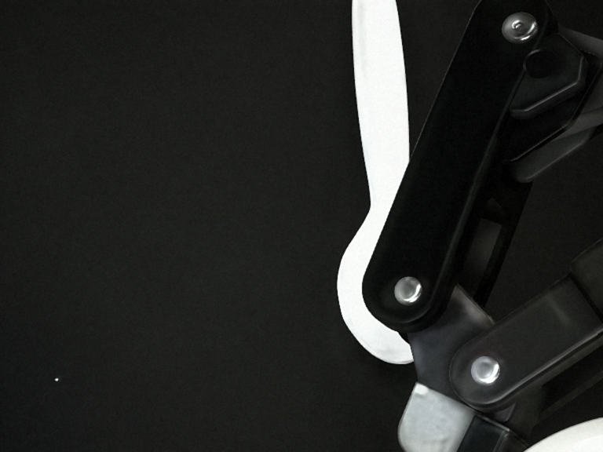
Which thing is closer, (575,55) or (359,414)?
(575,55)

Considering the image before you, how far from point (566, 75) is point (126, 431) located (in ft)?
0.627

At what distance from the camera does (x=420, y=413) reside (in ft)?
1.185

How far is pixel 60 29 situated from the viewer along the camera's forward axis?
0.605 meters

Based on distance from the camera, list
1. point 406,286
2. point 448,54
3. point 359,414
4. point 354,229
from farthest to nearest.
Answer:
point 448,54 → point 354,229 → point 359,414 → point 406,286

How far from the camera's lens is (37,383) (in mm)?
527

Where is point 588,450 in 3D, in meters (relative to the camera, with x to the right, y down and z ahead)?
(0.046, 0.036, 0.353)

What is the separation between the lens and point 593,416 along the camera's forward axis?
1.686ft

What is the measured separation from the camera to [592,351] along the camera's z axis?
0.355 metres

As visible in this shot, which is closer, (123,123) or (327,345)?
(327,345)

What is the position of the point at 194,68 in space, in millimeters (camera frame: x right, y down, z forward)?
(-29, -42, 593)

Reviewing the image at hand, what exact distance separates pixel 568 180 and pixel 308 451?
0.344 feet

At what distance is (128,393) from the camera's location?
0.524 metres

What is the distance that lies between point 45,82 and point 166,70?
0.032 metres

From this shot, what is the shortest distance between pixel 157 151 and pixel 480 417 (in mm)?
234

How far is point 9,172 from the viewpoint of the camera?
57.2 centimetres

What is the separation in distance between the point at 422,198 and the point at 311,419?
6.37 inches

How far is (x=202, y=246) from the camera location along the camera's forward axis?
1.814 ft

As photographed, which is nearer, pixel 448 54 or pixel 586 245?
pixel 586 245

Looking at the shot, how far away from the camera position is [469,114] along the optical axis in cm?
36.4

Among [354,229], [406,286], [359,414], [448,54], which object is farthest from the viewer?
[448,54]

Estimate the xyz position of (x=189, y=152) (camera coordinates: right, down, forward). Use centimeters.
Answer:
(-2.9, -1.9, 57.4)

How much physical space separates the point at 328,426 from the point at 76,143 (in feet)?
0.370
